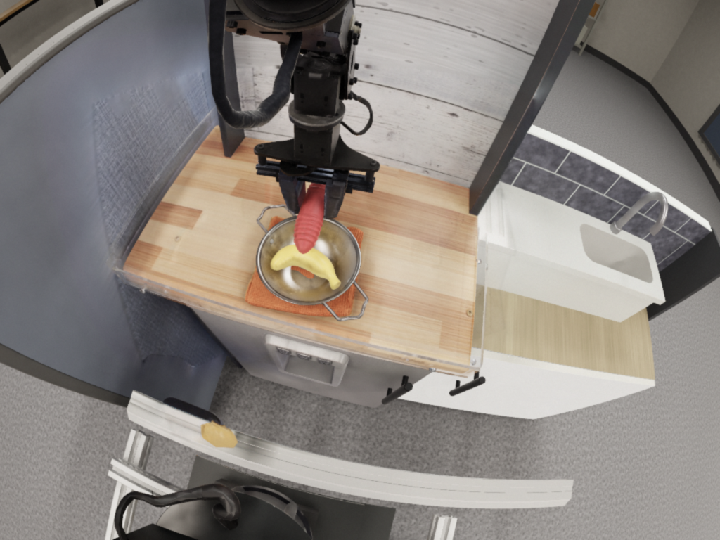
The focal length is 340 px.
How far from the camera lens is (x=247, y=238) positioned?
0.355 metres

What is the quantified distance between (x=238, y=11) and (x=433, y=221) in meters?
0.329

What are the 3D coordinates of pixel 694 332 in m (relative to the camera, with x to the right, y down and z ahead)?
(1.719, 0.320, 1.095)

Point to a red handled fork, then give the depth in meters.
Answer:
[309,230], 0.280 meters

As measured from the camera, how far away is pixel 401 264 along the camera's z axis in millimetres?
361

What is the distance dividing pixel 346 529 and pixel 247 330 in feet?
0.949

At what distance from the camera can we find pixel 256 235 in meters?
0.358

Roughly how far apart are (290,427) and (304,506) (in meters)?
0.620

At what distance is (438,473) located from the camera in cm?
76.9

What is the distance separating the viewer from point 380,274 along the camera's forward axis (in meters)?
0.353

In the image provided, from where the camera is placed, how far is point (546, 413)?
738mm

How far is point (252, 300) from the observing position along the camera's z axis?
1.016 ft

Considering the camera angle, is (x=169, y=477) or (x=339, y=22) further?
(x=169, y=477)

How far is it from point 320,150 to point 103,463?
3.374ft

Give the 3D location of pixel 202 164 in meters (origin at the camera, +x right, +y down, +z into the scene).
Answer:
(-0.211, -0.141, 0.403)

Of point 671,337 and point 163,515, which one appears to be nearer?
point 163,515

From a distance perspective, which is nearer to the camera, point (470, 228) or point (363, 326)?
point (363, 326)

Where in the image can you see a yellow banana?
[288,258]

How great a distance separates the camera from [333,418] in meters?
0.818
